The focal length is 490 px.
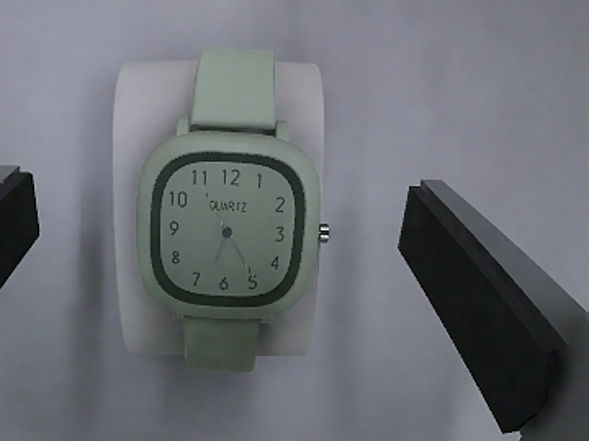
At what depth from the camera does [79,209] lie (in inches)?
5.24

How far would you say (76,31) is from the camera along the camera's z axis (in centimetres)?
12.8

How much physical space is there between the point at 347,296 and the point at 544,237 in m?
0.073

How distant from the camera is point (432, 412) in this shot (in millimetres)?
155

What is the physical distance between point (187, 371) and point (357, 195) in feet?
0.241

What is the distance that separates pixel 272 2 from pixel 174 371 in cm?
11.5

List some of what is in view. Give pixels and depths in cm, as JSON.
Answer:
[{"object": "pale green watch", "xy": [247, 193], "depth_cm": 8.8}]

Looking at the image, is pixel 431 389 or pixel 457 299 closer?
pixel 457 299

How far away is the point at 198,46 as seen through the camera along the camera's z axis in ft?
0.441

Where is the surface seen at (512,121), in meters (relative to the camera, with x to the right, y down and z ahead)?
(0.073, -0.031, 0.151)

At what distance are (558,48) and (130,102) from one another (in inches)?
5.77

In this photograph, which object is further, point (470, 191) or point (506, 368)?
point (470, 191)

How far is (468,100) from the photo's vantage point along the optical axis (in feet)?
0.484

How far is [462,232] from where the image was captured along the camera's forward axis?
0.069m

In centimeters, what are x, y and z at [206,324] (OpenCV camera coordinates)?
(-1.8, 2.1, 9.8)

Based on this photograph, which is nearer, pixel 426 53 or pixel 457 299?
pixel 457 299

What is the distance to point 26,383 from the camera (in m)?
0.135

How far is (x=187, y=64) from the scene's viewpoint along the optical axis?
9.7 centimetres
